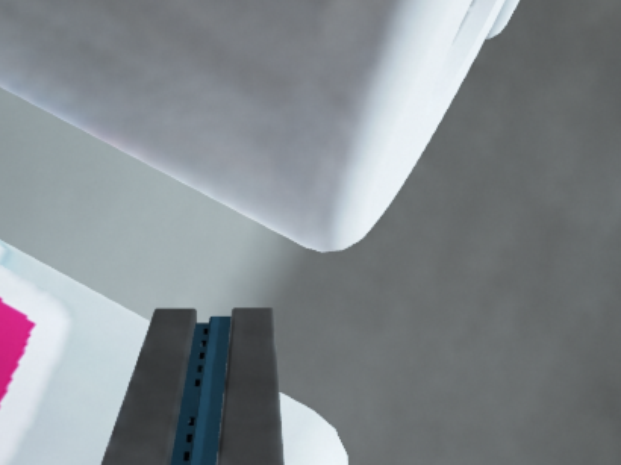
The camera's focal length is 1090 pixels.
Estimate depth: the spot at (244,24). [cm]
15.4 cm.
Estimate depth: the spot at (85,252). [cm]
68.9 cm.
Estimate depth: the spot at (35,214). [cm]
69.5 cm.
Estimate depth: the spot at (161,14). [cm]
15.8 cm.
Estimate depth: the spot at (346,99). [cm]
15.4 cm.
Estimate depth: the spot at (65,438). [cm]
24.8 cm.
